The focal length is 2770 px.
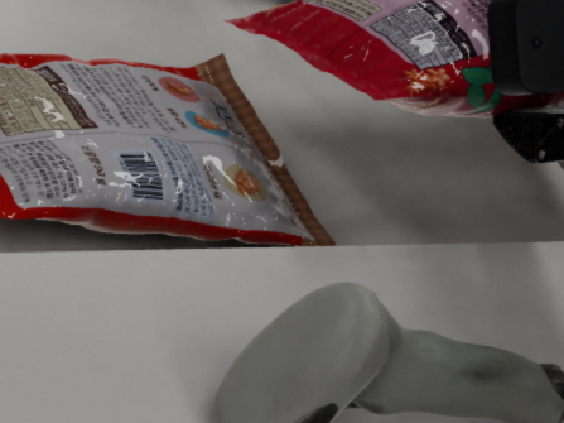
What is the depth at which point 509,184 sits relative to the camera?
1.63 meters

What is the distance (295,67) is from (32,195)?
0.973 feet

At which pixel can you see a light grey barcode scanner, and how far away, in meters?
[348,345], 1.272 meters

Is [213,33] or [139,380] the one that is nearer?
[139,380]

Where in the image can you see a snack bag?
(19, 149)

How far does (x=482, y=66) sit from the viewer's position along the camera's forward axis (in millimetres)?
1480

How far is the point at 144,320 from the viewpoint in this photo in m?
1.37

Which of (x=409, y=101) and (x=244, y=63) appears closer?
(x=409, y=101)

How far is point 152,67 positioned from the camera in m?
1.57

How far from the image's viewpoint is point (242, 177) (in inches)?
58.99

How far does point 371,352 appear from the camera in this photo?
4.182ft

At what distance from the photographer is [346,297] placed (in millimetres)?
1284

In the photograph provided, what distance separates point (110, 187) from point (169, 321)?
0.325 feet

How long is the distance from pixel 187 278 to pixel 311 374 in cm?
14.7

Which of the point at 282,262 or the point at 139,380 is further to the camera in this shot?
the point at 282,262

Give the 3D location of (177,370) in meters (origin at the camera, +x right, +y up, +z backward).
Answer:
(-0.051, -0.077, -1.344)

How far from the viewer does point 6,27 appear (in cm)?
161.6

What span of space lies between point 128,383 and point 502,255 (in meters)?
0.26

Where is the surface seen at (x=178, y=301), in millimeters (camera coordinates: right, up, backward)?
(-52, -45, -1386)
